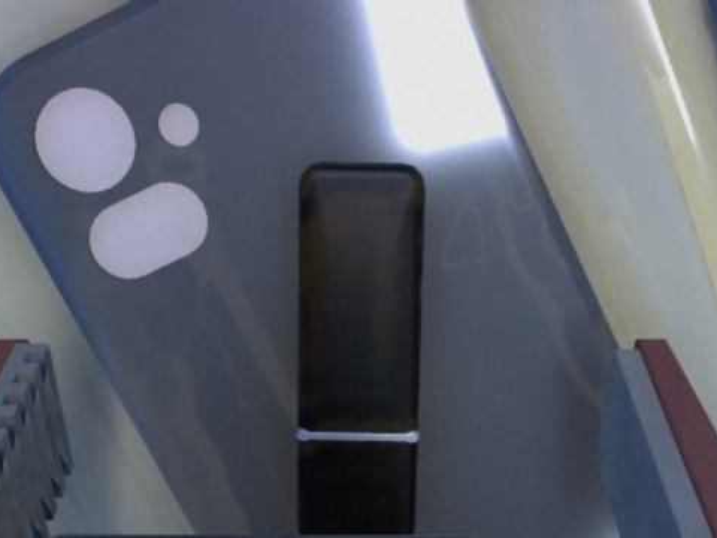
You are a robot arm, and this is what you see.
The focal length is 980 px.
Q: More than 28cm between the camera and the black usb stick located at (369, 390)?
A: nope
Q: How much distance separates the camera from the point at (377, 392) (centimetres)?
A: approx. 14.4cm
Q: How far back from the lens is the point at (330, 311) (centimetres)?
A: approx. 14.2cm
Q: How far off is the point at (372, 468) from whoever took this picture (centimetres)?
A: approx. 14.6cm
